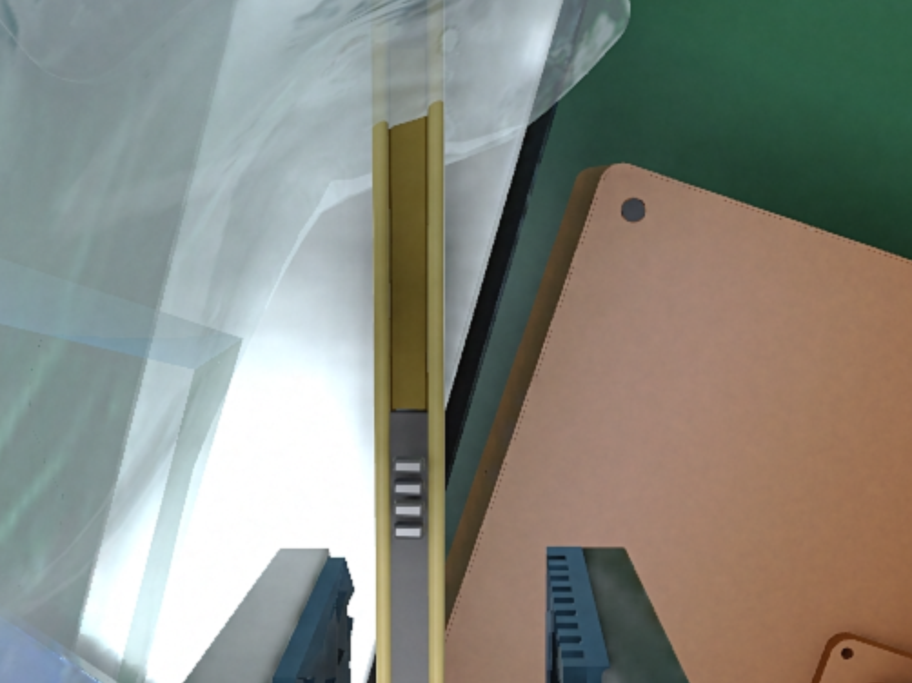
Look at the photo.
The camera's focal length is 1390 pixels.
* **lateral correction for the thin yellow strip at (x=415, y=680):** left by 0.008 metres
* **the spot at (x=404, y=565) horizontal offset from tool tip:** left by 0.009 metres
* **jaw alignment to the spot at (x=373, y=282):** left by 0.013 metres, up by 0.038 metres
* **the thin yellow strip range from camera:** 0.218 metres
